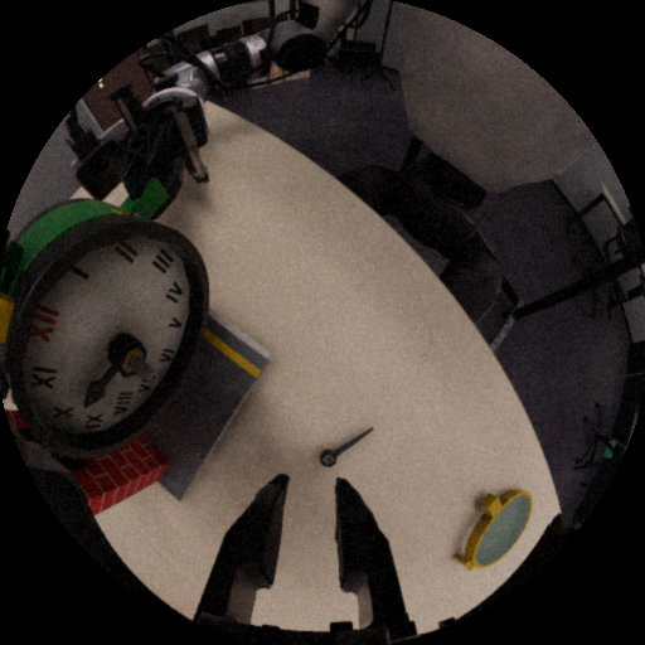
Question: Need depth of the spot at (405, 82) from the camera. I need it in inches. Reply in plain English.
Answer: Depth: 4.8 inches.

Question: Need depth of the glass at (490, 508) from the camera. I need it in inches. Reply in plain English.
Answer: Depth: 4.4 inches.

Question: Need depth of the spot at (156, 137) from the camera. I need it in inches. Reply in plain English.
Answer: Depth: 2.8 inches.

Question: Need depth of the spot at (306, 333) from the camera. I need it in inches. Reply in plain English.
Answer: Depth: 6.5 inches.

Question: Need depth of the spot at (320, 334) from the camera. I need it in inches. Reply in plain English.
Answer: Depth: 6.5 inches.

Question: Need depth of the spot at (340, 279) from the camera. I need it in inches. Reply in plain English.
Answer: Depth: 6.9 inches.

